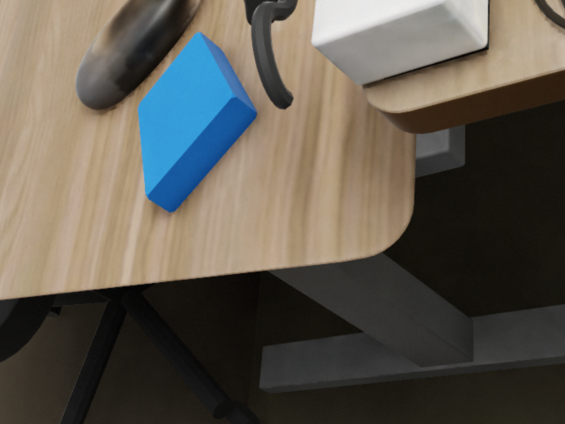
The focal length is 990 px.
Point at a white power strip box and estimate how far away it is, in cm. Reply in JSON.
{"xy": [409, 9], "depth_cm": 44.2}
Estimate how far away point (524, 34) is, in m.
0.454
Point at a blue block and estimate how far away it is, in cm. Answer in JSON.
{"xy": [208, 107], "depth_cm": 71.8}
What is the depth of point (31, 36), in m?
0.998
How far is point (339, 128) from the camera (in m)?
0.667
